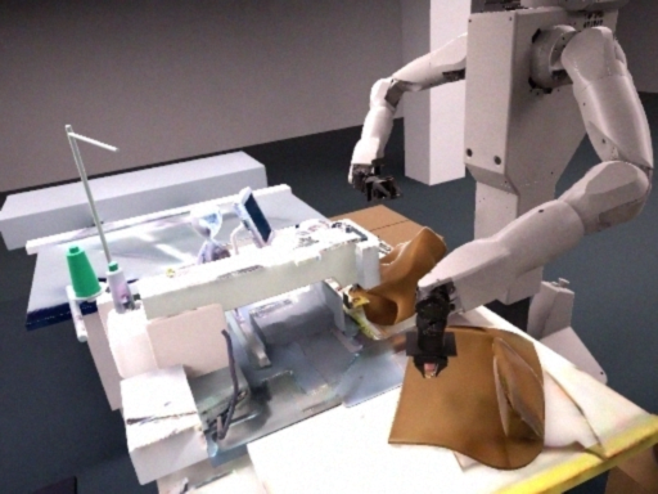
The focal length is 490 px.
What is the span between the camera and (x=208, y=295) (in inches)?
45.48

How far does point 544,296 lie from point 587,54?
3.110 feet

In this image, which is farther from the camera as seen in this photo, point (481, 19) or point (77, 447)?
point (77, 447)

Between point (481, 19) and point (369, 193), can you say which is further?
point (369, 193)

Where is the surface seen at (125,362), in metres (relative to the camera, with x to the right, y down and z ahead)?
(-0.480, 0.271, 1.144)

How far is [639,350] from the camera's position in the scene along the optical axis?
7.941 ft

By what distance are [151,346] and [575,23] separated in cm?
137.0

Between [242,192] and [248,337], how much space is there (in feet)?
1.993

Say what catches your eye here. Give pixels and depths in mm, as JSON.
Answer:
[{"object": "monitor", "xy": [260, 238], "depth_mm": 1663}, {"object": "dark bent rod", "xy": [220, 435], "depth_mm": 1014}, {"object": "grey rail", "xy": [253, 349], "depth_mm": 1224}, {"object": "sewing machine", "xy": [189, 331], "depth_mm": 1162}]

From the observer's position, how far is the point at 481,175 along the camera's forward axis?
1510 mm

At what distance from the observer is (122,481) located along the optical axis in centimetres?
197.1

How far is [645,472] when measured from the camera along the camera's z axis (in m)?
1.208

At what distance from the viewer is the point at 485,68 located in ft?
4.404

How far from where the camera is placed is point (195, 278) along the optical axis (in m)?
1.163

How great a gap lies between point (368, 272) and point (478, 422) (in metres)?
0.464

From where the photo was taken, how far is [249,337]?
1.268 metres

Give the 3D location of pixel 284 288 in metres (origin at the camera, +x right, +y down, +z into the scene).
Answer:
(-0.113, 0.107, 1.239)

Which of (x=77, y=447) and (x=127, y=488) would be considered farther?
(x=77, y=447)
